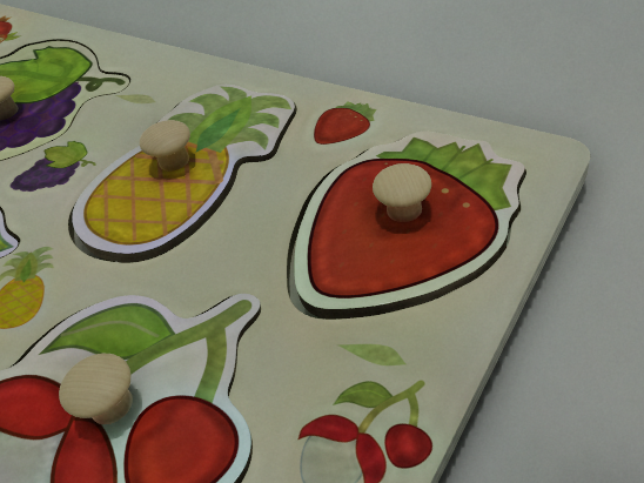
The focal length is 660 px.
### From the camera, how far is the point at (384, 17)?
Measured from the camera, the point at (384, 17) is 23.0 cm away.

### Tell me how far into the scene the fruit puzzle board at (320, 417) sits, measured from the camera.
The image puts the fruit puzzle board at (320, 417) at a depth of 12.0 cm.

### How distant is the point at (91, 160) from the fruit puzzle board at (320, 417)?
A string stretched from the fruit puzzle board at (320, 417) to the point at (91, 160) would measure 10.5 cm.

### Tell me the distance from the viewpoint to the point at (641, 151).
Looking through the camera, the point at (641, 151) is about 16.6 cm away.

